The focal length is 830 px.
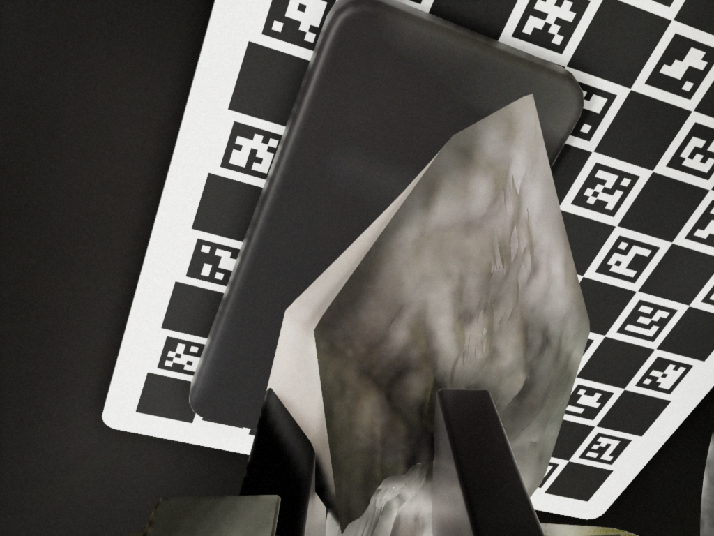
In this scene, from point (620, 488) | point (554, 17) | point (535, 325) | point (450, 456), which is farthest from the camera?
point (620, 488)

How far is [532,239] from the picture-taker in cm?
12.1

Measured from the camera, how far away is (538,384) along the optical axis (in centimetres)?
12.7

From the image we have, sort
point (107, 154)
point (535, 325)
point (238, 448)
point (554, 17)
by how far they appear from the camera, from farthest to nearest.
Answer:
point (238, 448) → point (107, 154) → point (554, 17) → point (535, 325)

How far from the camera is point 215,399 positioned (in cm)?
26.9

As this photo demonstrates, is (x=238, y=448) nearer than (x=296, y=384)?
No

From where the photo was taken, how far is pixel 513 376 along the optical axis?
12.2cm

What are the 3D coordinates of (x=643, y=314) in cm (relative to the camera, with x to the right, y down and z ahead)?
(9.4, 1.5, 27.1)

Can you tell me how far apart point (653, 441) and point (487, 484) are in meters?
0.250

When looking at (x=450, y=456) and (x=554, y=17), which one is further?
(x=554, y=17)

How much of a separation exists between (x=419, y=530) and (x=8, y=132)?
166mm

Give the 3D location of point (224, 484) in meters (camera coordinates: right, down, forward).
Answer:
(-0.051, 0.083, 0.320)

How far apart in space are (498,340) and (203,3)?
0.130 m

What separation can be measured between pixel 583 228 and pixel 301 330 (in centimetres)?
17.0

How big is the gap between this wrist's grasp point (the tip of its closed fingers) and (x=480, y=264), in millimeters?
29

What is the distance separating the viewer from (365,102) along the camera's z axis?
0.683 feet

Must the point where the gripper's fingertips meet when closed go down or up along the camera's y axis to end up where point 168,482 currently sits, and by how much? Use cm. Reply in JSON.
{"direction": "down", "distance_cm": 5.7}

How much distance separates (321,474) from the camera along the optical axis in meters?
0.088

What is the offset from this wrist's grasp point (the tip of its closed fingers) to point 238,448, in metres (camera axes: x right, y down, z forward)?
(-0.045, 0.040, 0.188)

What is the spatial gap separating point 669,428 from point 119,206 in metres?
0.210

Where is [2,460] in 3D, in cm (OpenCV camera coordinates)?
(-13.0, 7.1, 30.5)

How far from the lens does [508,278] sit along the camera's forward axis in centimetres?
11.8

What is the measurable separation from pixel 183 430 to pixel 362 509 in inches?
8.45

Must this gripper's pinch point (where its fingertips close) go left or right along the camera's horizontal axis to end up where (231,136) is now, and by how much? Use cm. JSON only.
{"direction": "left", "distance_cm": 3.6}

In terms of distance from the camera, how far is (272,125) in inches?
8.73

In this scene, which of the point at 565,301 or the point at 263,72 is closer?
the point at 565,301

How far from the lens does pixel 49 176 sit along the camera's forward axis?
234 millimetres
